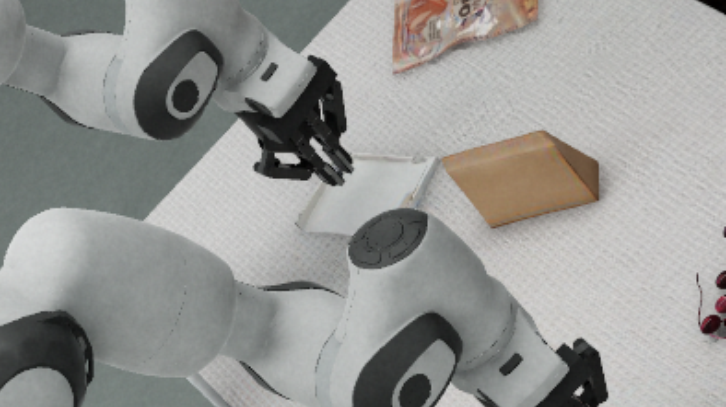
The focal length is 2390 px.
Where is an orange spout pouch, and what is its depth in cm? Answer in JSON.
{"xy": [485, 2], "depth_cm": 259.0}
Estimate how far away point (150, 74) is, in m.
2.292
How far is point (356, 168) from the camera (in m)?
2.582
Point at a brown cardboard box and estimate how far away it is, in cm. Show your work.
Pixel: (526, 175)
Edge pixels: (464, 193), (594, 158)
Span in pixels = √((594 - 464)² + (193 - 158)²) = 135 px
Physical span ≈ 13.2 cm
Depth = focal length × physical span / span in pixels = 2390 × 13.2 / 135 = 233.7 cm
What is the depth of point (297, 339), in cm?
195.3
